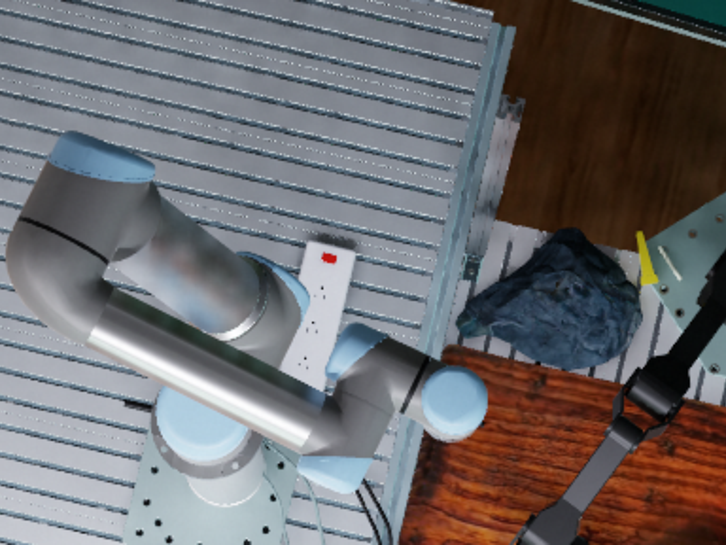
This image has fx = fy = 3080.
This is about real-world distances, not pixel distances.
[INFO] direct distance point (10, 386)–point (150, 386): 20 centimeters
[INFO] dist point (503, 377) to point (534, 120): 92 centimeters
[INFO] Distance (point (301, 252), point (605, 509)): 59 centimeters
[INFO] camera-to-point (150, 386) distance: 450 centimeters
[INFO] point (10, 386) depth estimate: 450 centimeters
[INFO] point (605, 509) camera range: 454 centimeters
